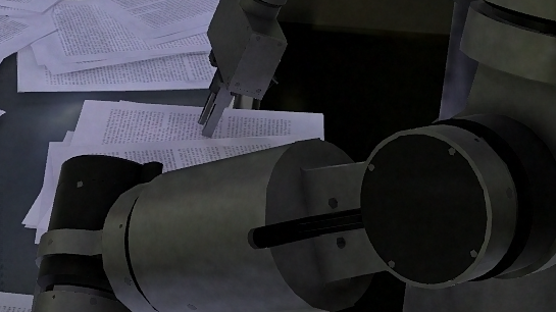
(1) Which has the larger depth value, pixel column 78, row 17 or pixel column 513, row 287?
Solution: pixel column 78, row 17
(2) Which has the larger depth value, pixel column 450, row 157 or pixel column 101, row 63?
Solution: pixel column 101, row 63
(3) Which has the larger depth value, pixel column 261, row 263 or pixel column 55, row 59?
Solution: pixel column 55, row 59
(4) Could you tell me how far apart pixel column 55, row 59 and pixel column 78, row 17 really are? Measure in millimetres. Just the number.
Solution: 128
